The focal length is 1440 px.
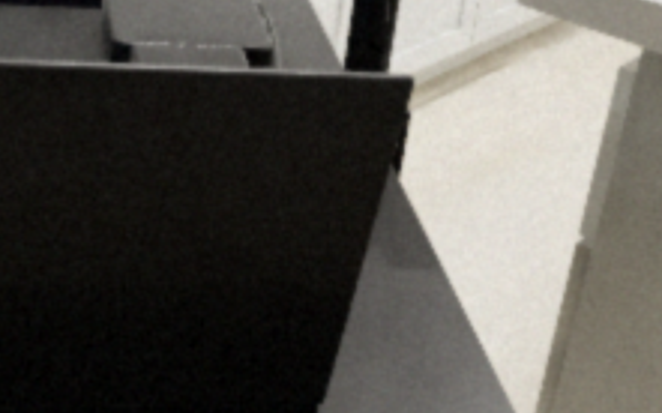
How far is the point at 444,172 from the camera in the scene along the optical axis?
290.3 centimetres

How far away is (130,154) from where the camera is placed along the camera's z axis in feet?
1.90

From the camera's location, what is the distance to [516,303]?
8.176 ft

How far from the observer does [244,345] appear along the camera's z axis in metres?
0.67

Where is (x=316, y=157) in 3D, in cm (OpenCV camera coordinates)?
(-0.6, -2.0, 59.5)

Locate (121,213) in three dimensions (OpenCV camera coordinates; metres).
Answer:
(-0.088, 0.003, 0.601)

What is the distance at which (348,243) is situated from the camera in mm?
636

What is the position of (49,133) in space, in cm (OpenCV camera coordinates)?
(-11.1, -2.9, 56.3)

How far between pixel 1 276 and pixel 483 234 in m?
2.12

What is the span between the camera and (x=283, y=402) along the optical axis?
710 mm

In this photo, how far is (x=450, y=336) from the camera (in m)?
0.82

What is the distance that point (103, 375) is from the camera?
674 mm

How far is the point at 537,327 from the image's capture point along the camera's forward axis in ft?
7.98

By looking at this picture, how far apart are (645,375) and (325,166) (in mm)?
694
